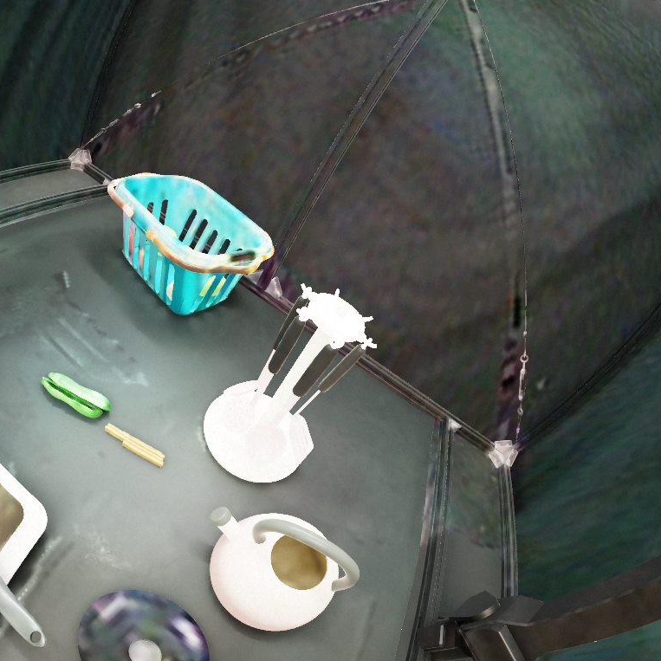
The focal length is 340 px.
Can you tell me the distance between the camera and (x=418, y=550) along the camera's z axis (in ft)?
1.234

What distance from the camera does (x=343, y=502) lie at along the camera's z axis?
386 millimetres

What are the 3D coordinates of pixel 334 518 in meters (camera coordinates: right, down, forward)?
(0.005, 0.222, 0.362)

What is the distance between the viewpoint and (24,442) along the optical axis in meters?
0.226

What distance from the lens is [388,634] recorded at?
0.267 m

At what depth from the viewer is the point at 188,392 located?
389mm

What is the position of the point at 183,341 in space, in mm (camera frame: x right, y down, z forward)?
(-203, 16, 442)

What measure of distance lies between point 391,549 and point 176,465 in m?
0.275

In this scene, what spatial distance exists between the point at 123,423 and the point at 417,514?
39.7 centimetres

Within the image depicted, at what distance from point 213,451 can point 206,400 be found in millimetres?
76

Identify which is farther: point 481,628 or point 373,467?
point 373,467

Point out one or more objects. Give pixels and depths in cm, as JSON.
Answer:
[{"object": "toy ladle", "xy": [266, 450], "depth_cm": 34.1}, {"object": "green toy vegetable", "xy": [91, 395], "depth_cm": 29.2}, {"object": "toy kettle", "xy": [299, 585], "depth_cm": 27.7}, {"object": "toy skimmer", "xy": [288, 342], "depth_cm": 27.7}, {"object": "toy turner", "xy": [346, 366], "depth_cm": 29.2}, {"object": "light brown sticks", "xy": [132, 444], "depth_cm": 29.5}]

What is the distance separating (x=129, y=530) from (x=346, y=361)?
25.7cm

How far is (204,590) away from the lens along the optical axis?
0.762ft

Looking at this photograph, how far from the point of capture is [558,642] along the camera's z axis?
14.3 centimetres

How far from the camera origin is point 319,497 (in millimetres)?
375

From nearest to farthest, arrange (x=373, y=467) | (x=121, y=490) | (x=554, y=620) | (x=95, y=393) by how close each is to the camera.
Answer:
(x=554, y=620) → (x=121, y=490) → (x=95, y=393) → (x=373, y=467)

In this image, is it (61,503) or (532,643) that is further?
(61,503)
